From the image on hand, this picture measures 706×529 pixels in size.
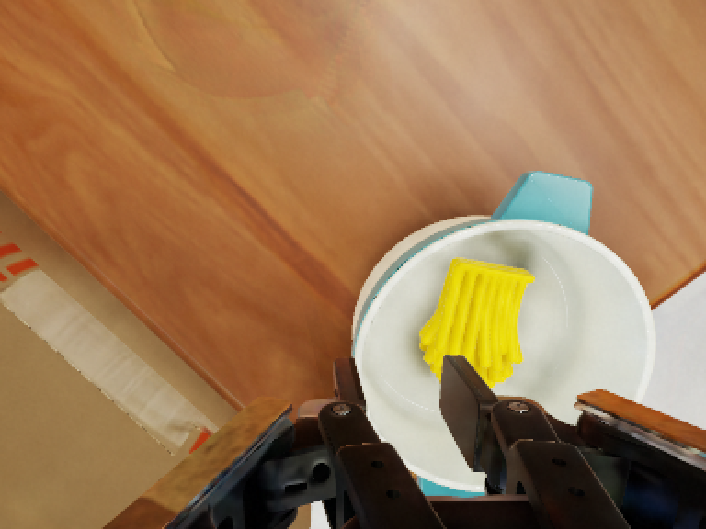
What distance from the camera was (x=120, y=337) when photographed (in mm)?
276

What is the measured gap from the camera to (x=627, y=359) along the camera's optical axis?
0.232 m

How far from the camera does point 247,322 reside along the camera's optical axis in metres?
0.265

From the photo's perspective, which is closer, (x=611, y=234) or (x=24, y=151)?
(x=24, y=151)

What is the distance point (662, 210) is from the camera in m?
0.272

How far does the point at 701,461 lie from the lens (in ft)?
0.336

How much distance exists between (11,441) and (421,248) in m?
0.193

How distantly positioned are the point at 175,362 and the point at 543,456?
0.261 metres

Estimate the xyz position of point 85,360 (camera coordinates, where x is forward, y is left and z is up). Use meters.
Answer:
(0.242, 0.145, -0.052)

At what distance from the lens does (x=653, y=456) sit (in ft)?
0.355

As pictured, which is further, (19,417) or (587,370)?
(587,370)

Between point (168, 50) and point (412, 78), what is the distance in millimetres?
117

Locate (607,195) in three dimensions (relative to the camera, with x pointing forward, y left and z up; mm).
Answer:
(268, -122, 31)

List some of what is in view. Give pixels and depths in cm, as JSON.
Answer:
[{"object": "yellow toy", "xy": [464, 303], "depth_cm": 24.9}]

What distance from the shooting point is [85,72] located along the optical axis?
23.5 centimetres

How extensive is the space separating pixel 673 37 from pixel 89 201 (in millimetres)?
288

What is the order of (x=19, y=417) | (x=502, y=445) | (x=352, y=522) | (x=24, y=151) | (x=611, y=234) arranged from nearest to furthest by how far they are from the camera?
1. (x=352, y=522)
2. (x=502, y=445)
3. (x=19, y=417)
4. (x=24, y=151)
5. (x=611, y=234)

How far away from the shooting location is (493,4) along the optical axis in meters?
0.248
